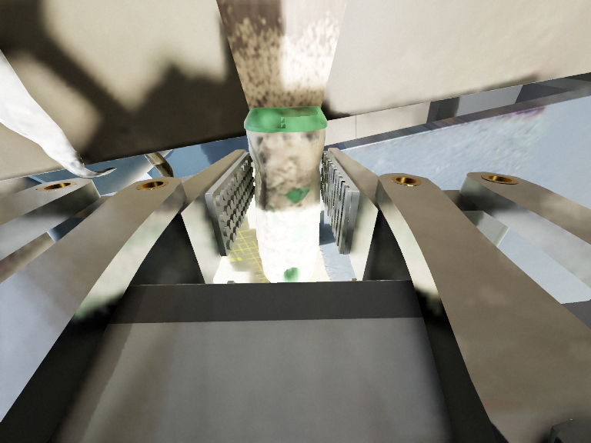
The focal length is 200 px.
Which is closer to where the photo was taken from, point <432, 2> or point <331, 2>?
Options: point <432, 2> | point <331, 2>
-> point <331, 2>
What's the 3D distance point <28, 253> to the putty knife at <284, 38>?
Options: 472 mm | 288 mm
-> 472 mm
What's the distance from my viewpoint to the putty knife at <284, 38>?
Options: 66 mm | 93 mm
-> 66 mm
Quick check: how far is point <432, 2> from point <297, 85>?
Options: 92 mm | 133 mm
-> 92 mm
How far away does point <48, 107> sit from the point where this was shot?
Options: 218 mm | 126 mm | 73 mm
-> 126 mm
What is the distance between the camera and point <28, 253>?
Options: 297 mm | 139 mm
-> 297 mm
Report the depth value at point <552, 23>.
Options: 226 mm | 105 mm
-> 105 mm
